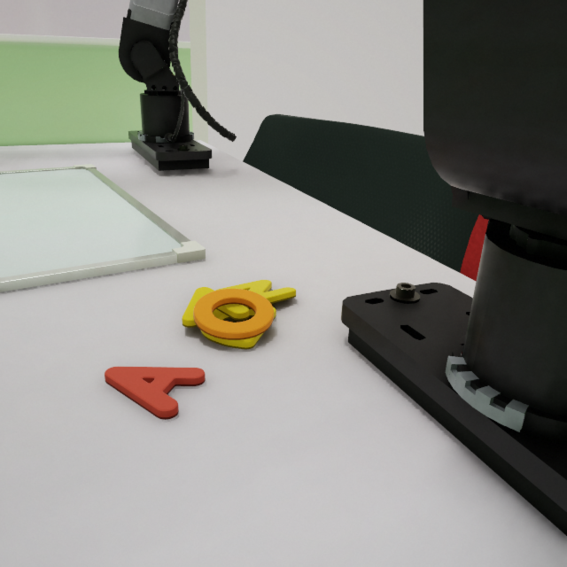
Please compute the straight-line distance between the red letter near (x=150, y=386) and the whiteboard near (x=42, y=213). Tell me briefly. ~29.7 centimeters
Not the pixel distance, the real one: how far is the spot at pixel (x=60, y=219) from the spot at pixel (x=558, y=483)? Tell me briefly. 40.7 centimeters
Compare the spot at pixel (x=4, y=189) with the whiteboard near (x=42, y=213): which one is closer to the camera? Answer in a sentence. That's the whiteboard near (x=42, y=213).
